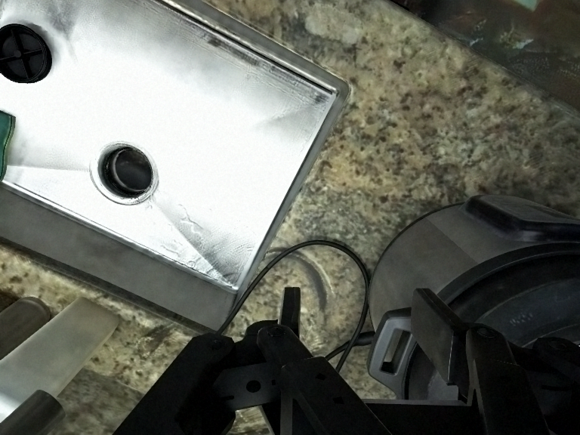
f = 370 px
Depth of the black sink drain stopper @ <22, 47> from the viewer (centimetres)? -> about 55.2 cm
How far is the surface at <427, 131> from me, looking through this camera (centimetres)? -> about 42.9 cm
What depth does the camera see the surface at <275, 378> at (centimetres)? -> about 11.5 cm
The surface at <418, 429> to the black sink drain stopper @ <22, 47>, how far (centimetres)? -> about 70.5 cm
Give the depth of the surface at <38, 335> relative to the camera. Measure in centimetres. -> about 41.8 cm
Distance of the surface at <418, 429> from the lens (centimetres)? -> about 8.4 cm
depth from camera for the surface at <308, 176>
Measure in centimetres. -> about 45.0 cm
